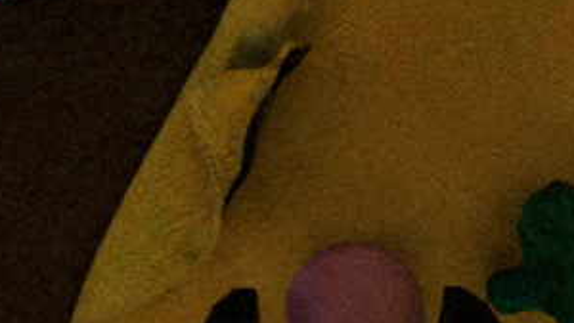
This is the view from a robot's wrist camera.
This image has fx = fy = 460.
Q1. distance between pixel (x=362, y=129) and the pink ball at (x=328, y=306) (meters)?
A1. 0.053

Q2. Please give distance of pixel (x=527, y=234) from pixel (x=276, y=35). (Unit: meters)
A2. 0.085

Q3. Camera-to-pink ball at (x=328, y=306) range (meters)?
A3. 0.127

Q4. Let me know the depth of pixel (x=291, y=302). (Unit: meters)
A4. 0.137

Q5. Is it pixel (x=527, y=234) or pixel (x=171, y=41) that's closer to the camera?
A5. pixel (x=527, y=234)

